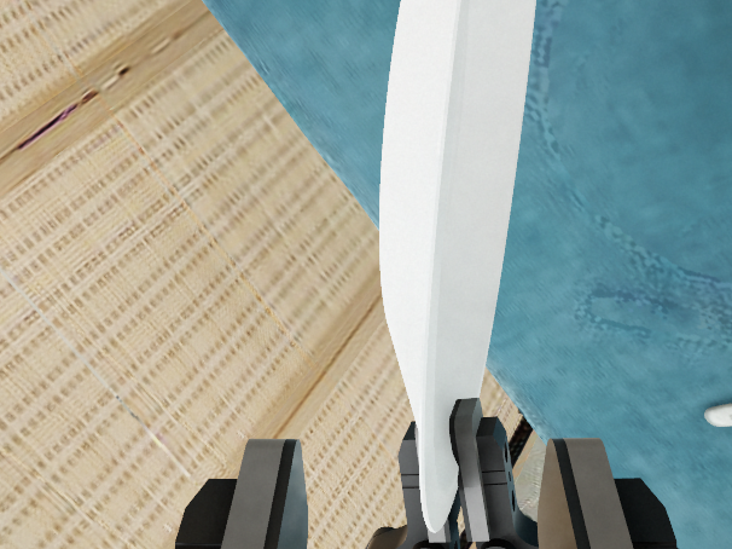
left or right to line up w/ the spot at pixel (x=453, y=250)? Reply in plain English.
The spot at pixel (x=453, y=250)? right.
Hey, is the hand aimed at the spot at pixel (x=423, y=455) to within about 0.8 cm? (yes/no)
no
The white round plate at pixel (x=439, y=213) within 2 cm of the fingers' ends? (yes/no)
no
